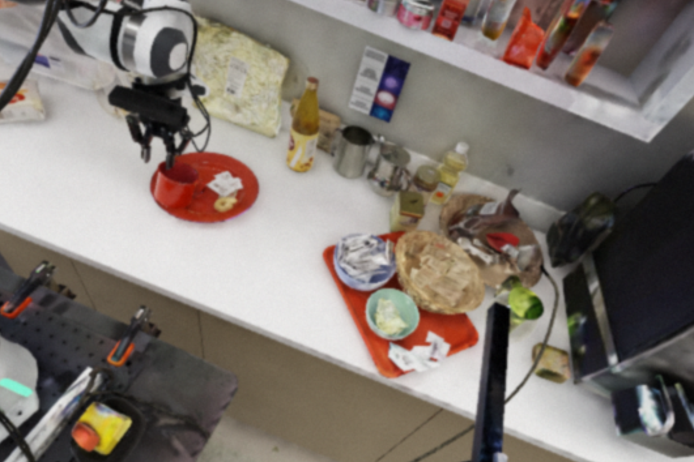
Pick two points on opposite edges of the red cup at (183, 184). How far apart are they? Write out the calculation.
Real span ≈ 11.7 cm
Edges: (157, 181), (206, 188)
Span in the image = √((206 − 157)² + (188 − 181)²) = 49 px
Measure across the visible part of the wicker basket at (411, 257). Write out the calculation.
Real span ≈ 23.1 cm
Edges: (402, 236), (470, 311)
Span in the image = √((470 − 402)² + (311 − 236)²) = 101 px
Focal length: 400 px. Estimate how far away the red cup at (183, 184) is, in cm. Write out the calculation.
Distance = focal length × real span ÷ span in the image = 400 × 11.7 ÷ 49 = 95.5 cm
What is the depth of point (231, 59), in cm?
113.3
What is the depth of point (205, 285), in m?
0.876
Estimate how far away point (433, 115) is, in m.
1.116
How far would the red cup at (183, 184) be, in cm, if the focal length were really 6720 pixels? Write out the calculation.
Distance = focal length × real span ÷ span in the image = 6720 × 11.7 ÷ 49 = 1604.6 cm
